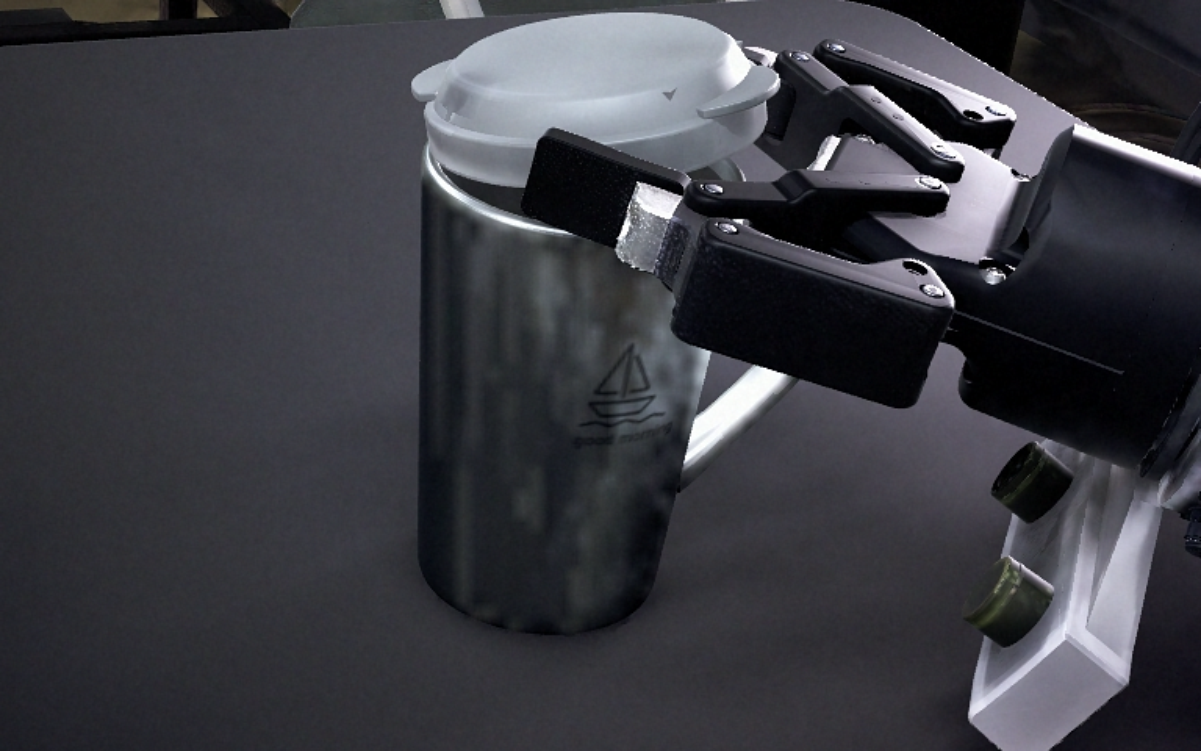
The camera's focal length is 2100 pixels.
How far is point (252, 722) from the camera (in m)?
0.53
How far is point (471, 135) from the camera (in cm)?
51.0
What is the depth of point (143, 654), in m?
0.55
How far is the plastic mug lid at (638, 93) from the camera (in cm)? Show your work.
True span ≈ 8.9 cm
Edge pixels: (424, 112), (780, 81)
Span in pixels = √((780 - 424)² + (112 - 81)²) = 357 px
Depth = focal length · true span / span in pixels = 2100 · 8.9 / 357 = 52.4 cm
